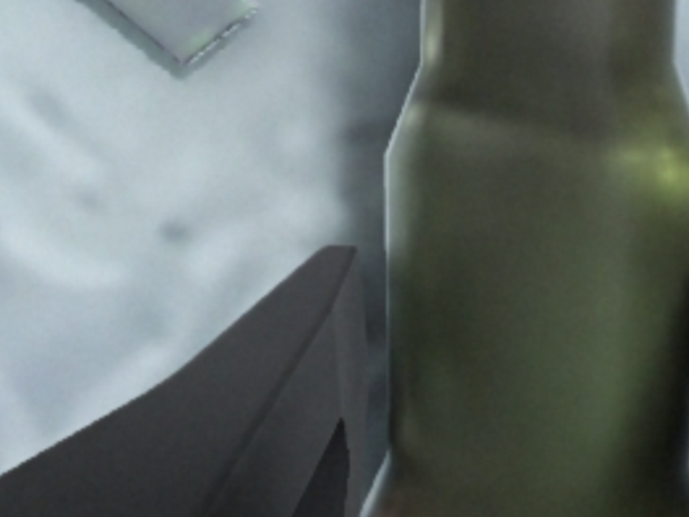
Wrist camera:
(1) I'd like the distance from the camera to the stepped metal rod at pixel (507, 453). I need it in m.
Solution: 0.123 m
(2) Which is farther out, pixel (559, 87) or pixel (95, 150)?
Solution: pixel (95, 150)
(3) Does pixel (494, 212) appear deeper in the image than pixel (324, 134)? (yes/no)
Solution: no
